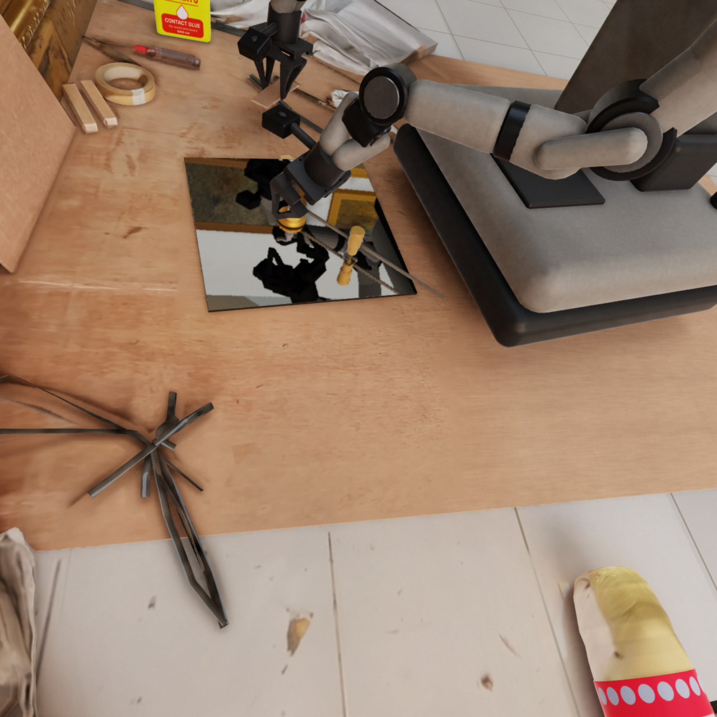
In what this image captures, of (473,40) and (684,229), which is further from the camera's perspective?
(473,40)

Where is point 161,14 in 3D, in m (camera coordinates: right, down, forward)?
(-0.421, -0.734, 1.000)

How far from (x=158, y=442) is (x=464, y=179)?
0.578 meters

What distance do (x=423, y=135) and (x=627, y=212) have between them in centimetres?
35.5

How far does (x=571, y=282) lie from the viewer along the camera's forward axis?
625mm

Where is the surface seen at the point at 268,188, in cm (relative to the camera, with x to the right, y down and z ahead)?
(-16.4, -30.8, 85.0)

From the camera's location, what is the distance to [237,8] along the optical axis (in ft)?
3.601

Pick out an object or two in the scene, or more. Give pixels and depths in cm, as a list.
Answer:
- black plastic strap (152,457): 54.2 cm
- tape roll (121,68): 91.2 cm
- wooden block (107,120): 83.1 cm
- screwdriver (180,57): 97.6 cm

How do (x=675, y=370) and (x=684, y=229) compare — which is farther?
(x=675, y=370)

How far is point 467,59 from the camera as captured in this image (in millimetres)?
1330

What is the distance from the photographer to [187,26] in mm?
1025

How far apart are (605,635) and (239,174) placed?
870mm

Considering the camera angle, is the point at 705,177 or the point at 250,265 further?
the point at 705,177

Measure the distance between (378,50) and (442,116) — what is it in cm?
72.5

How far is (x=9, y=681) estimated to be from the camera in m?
0.380

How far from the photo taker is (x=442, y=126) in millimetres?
570

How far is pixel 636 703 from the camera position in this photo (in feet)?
1.545

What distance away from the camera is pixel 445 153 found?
0.765m
